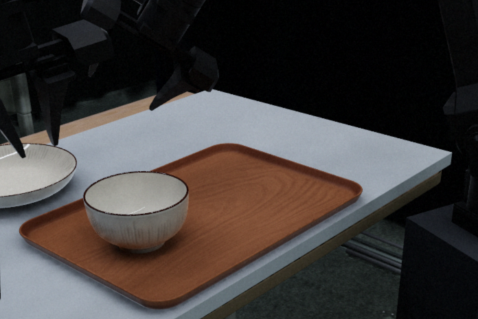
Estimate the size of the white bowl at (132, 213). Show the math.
True size ≈ 10.9 cm
Opposite edges: (86, 212), (187, 212)
Apparent size = 187 − 86 = 101 px
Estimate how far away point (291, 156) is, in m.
1.115
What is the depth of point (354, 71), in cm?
222.8
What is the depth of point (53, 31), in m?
0.723
